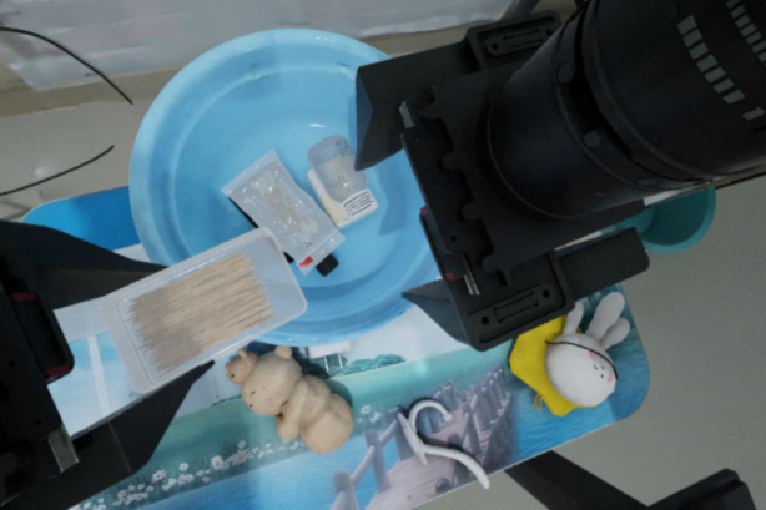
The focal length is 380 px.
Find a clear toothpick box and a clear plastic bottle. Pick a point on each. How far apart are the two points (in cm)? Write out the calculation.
Clear toothpick box: pixel (166, 323), depth ~ 19.9 cm
Clear plastic bottle: pixel (339, 166), depth ~ 34.7 cm
Offset in the image plane ~ 13.2 cm
Depth offset = 34.7 - 19.9 = 14.8 cm
Distance = sqrt(offset in the image plane**2 + depth offset**2) = sqrt(13.2**2 + 14.8**2) = 19.8 cm
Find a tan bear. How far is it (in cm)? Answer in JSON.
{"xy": [278, 389], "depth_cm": 32.0}
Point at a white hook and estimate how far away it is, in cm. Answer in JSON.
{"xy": [408, 429], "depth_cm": 35.6}
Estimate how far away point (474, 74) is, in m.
0.148
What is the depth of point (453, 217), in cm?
14.4
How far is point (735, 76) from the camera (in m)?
0.064
